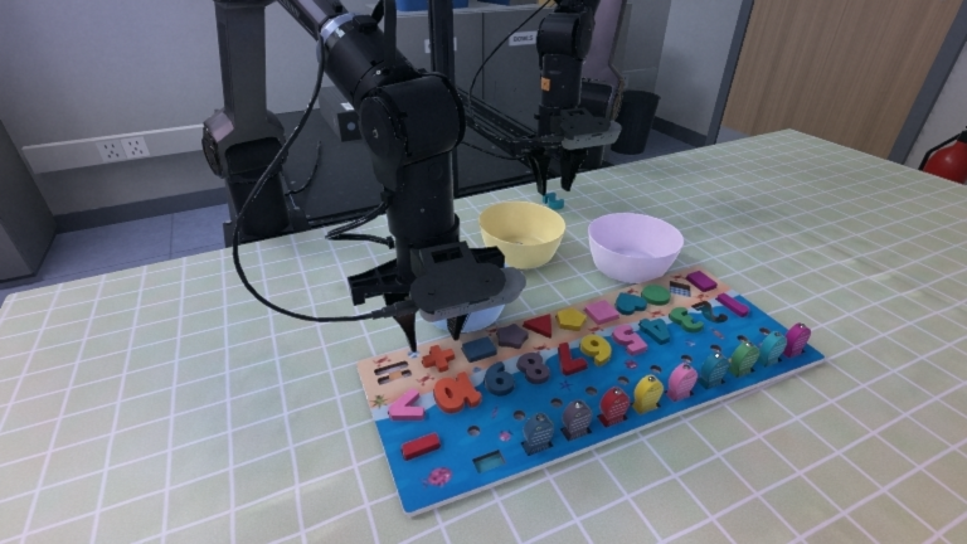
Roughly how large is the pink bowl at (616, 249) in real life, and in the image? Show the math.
Physical size ≈ 11.5 cm
Edges: (590, 248), (682, 248)
Size in the image = 682 - 590 = 92 px
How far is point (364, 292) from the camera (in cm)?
42.6
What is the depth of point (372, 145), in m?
0.368
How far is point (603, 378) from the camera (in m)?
0.486
